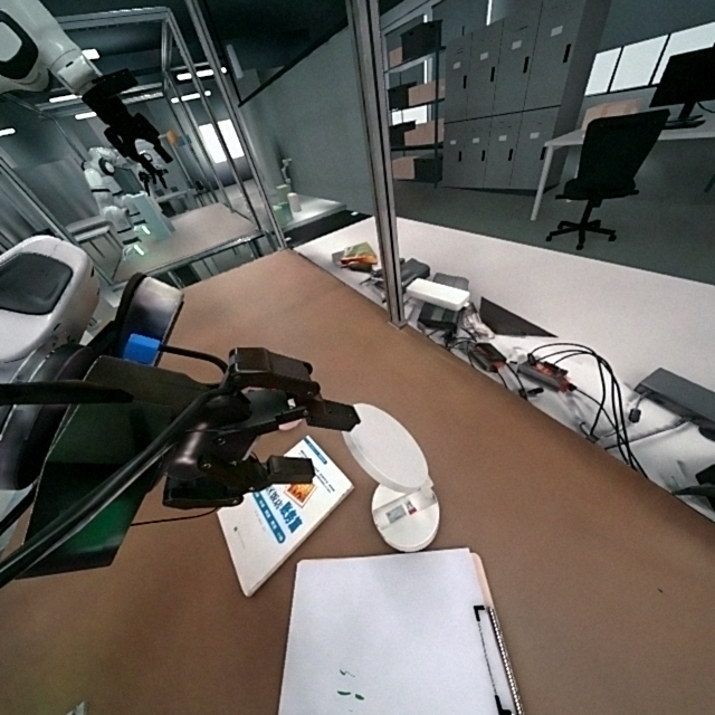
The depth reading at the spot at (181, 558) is 496 mm.
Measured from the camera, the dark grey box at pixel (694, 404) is 503 mm away.
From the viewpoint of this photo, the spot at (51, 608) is 476 mm away.
